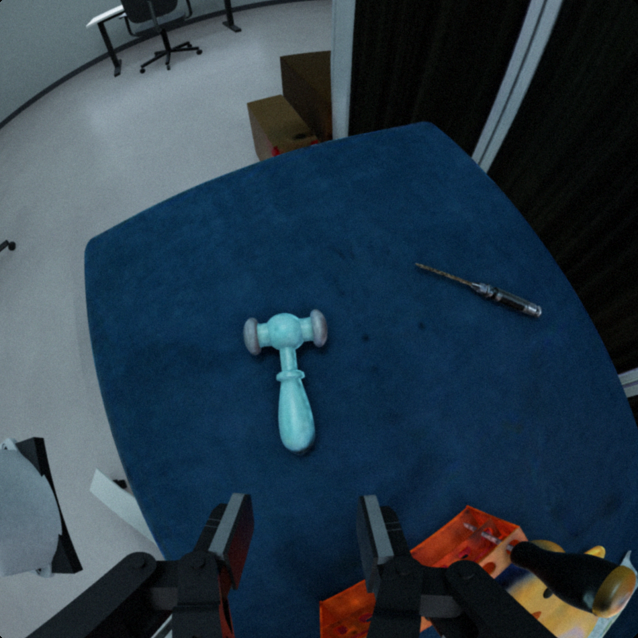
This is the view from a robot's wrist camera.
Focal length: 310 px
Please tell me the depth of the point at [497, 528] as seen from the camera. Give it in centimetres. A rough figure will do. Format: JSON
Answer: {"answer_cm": 19}
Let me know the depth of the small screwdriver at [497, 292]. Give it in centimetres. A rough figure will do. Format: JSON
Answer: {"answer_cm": 31}
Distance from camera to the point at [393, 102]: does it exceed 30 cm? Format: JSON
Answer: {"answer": true}
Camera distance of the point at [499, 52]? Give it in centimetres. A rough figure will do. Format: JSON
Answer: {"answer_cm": 31}
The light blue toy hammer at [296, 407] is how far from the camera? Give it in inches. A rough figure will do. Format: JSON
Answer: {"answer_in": 10}
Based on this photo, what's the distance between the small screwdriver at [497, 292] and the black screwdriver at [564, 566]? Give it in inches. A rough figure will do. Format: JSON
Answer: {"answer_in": 11}
